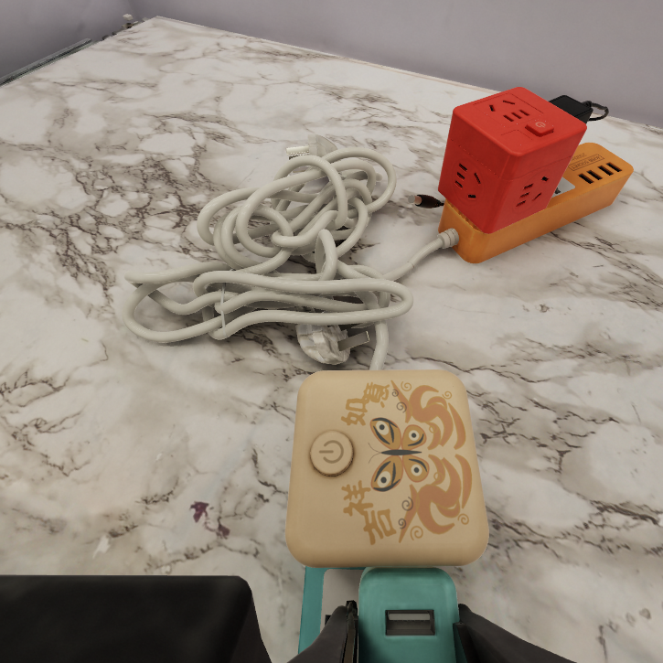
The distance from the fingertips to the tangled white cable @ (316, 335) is 13.2 cm.
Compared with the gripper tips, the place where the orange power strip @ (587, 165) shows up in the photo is higher.
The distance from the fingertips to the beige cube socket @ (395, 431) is 4.7 cm.
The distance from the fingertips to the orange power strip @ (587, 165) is 32.5 cm.
